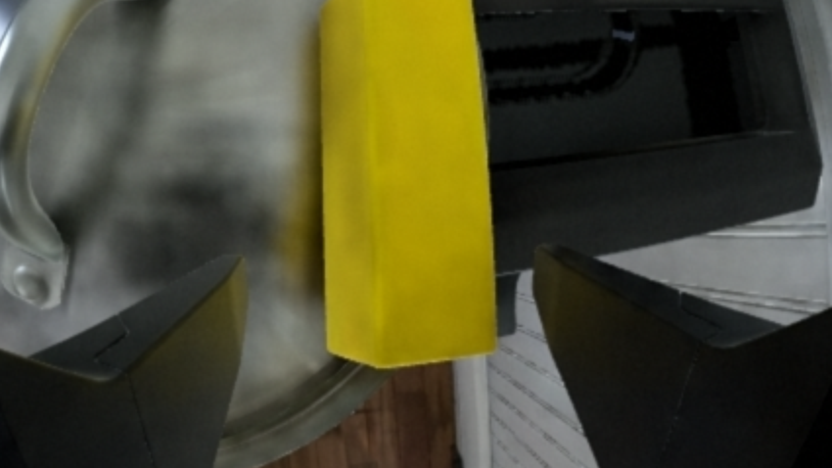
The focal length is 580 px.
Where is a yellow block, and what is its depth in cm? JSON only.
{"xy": [421, 304], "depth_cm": 10.6}
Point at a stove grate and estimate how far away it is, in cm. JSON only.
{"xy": [688, 179], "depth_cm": 15.4}
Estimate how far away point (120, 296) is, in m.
0.13
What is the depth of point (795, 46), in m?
0.16
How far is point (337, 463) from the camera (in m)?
1.04
